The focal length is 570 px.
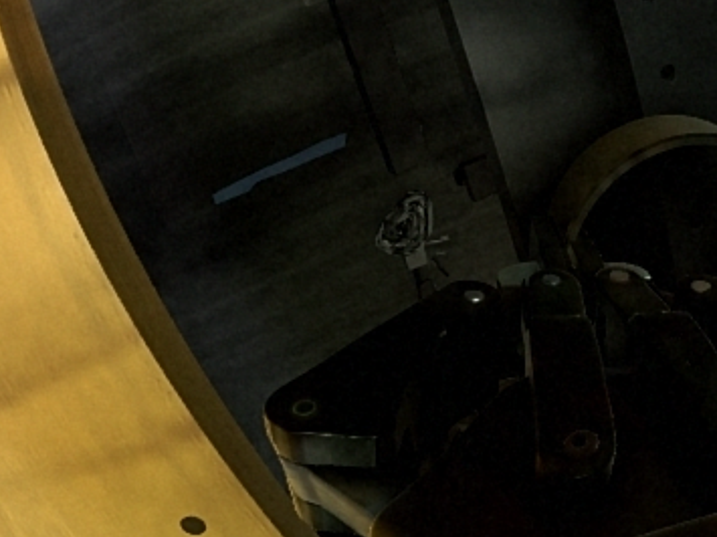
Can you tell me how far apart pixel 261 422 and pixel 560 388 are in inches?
44.09

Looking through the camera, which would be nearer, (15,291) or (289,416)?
(289,416)

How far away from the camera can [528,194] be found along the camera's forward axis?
0.554 feet

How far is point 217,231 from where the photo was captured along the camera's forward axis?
3.309 feet

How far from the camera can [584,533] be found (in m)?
0.066

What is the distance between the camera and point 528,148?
0.164 m

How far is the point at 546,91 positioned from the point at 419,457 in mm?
113

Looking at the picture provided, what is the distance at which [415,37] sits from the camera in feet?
3.086

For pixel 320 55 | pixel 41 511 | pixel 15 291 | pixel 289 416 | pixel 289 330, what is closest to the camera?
pixel 289 416

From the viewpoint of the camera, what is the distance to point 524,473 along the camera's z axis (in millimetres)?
79

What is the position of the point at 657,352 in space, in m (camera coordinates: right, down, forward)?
(0.051, 0.015, 0.088)

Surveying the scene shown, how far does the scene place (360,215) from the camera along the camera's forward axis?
3.380 ft

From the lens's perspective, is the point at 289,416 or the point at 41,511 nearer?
the point at 289,416

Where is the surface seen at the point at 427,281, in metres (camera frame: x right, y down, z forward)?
(0.122, 0.023, 1.006)

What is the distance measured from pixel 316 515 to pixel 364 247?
95.6 centimetres

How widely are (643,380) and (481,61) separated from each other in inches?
4.08

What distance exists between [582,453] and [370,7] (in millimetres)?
866

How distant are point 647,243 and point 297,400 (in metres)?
0.142

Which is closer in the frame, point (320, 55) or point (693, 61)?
point (693, 61)

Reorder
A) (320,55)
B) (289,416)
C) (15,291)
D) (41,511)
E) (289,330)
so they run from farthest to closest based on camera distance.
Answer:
1. (289,330)
2. (320,55)
3. (41,511)
4. (15,291)
5. (289,416)

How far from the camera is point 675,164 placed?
15.7 centimetres

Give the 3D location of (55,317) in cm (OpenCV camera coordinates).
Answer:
(-8.5, 1.4, 14.5)

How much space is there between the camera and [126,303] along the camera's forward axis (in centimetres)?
14.8
